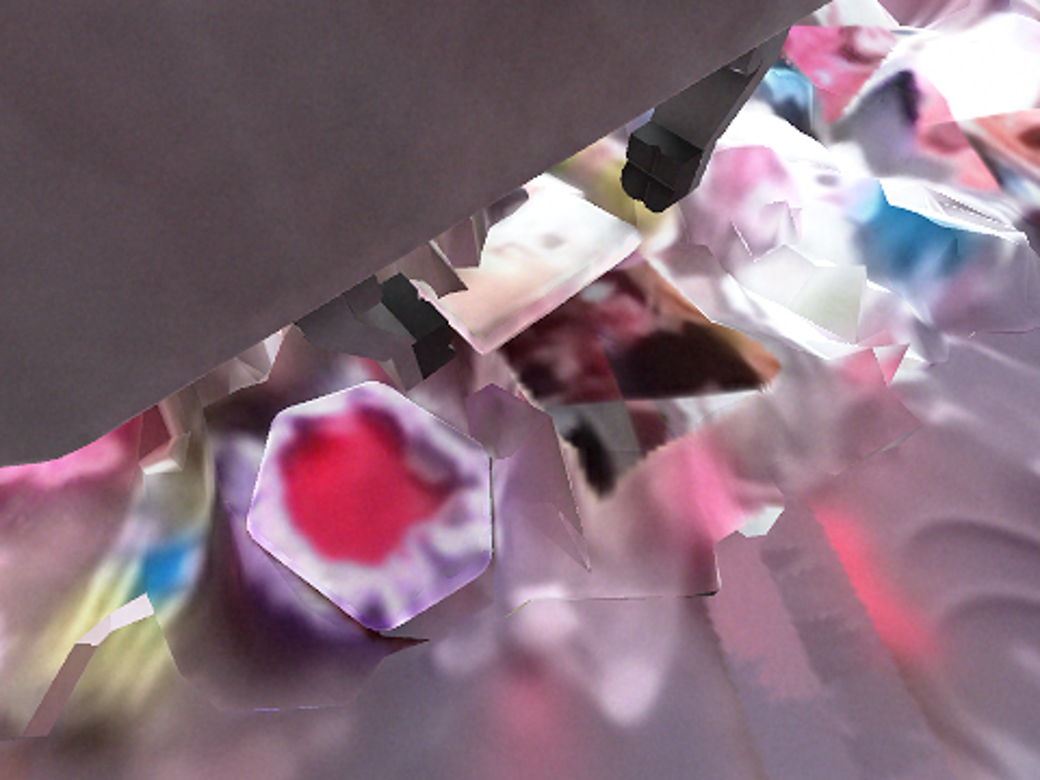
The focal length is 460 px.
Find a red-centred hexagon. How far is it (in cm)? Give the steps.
Location: (369, 512)
Edge pixels: (273, 418), (476, 577)
Apparent size = sqrt((476 - 273)^2 + (577 - 418)^2) = 258 px
Actual size ≈ 6.1 cm
Distance = focal length * actual size / apparent size = 460 * 6.1 / 258 = 10.9 cm
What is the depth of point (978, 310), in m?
0.15
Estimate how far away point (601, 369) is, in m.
0.12
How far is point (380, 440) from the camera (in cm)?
12.1
